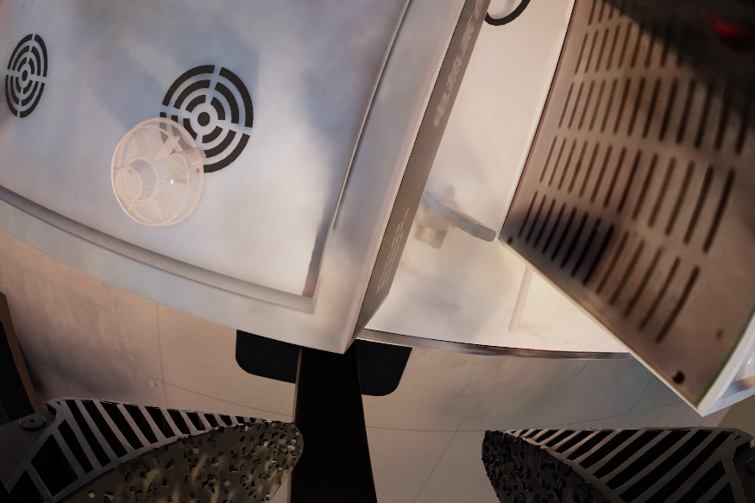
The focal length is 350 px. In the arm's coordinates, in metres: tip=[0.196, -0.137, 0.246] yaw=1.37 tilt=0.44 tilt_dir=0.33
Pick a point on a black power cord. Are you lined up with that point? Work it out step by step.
Black power cord: pixel (493, 22)
Where the gripper would land: (358, 226)
Error right in the picture ≈ 0.144 m
Error up in the picture ≈ 0.173 m
Picture right, in the arm's axes = (cos(yaw), sin(yaw)) = (cos(1.37), sin(1.37)) = (0.199, 0.980)
Picture up, in the arm's axes = (-sin(yaw), cos(yaw)) = (-0.980, 0.199)
Move = error right · picture right + error up · picture up = 0.144 · (0.199, 0.980) + 0.173 · (-0.980, 0.199) = (-0.141, 0.176) m
New position = tip + move = (0.196, -0.137) + (-0.141, 0.176) = (0.055, 0.039) m
Distance to move = √((-0.141)² + 0.176²) = 0.226 m
Lined up (within 0.02 m)? 0.226 ≥ 0.02, so no
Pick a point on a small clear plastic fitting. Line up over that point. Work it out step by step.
Small clear plastic fitting: pixel (156, 168)
Where the gripper would land: (358, 226)
Error right in the picture ≈ -0.129 m
Error up in the picture ≈ 0.048 m
Picture right, in the arm's axes = (cos(yaw), sin(yaw)) = (cos(1.37), sin(1.37)) = (0.199, 0.980)
Picture up, in the arm's axes = (-sin(yaw), cos(yaw)) = (-0.980, 0.199)
Move = error right · picture right + error up · picture up = -0.129 · (0.199, 0.980) + 0.048 · (-0.980, 0.199) = (-0.073, -0.117) m
New position = tip + move = (0.196, -0.137) + (-0.073, -0.117) = (0.123, -0.254) m
Distance to move = √((-0.073)² + (-0.117)²) = 0.138 m
Lined up to begin with (within 0.02 m)? 0.138 ≥ 0.02, so no
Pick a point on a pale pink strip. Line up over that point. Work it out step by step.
Pale pink strip: pixel (525, 289)
Where the gripper would land: (358, 226)
Error right in the picture ≈ 0.211 m
Error up in the picture ≈ -0.147 m
Picture right, in the arm's axes = (cos(yaw), sin(yaw)) = (cos(1.37), sin(1.37)) = (0.199, 0.980)
Picture up, in the arm's axes = (-sin(yaw), cos(yaw)) = (-0.980, 0.199)
Move = error right · picture right + error up · picture up = 0.211 · (0.199, 0.980) + (-0.147) · (-0.980, 0.199) = (0.186, 0.178) m
New position = tip + move = (0.196, -0.137) + (0.186, 0.178) = (0.382, 0.041) m
Distance to move = √(0.186² + 0.178²) = 0.257 m
Lined up to begin with (within 0.02 m)? 0.257 ≥ 0.02, so no
